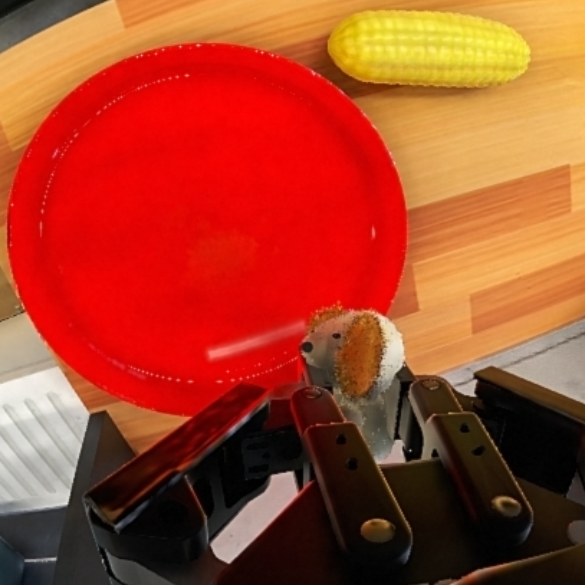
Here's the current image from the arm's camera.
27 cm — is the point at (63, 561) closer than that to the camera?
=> yes
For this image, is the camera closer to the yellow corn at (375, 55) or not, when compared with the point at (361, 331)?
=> no
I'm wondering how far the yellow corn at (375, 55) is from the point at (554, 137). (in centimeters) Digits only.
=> 12.3
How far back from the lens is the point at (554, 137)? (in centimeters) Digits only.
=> 21.2
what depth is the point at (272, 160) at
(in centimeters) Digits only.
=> 19.7
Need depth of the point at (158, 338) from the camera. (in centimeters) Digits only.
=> 23.1
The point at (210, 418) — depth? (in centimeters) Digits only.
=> 10.6
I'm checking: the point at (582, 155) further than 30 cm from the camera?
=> no
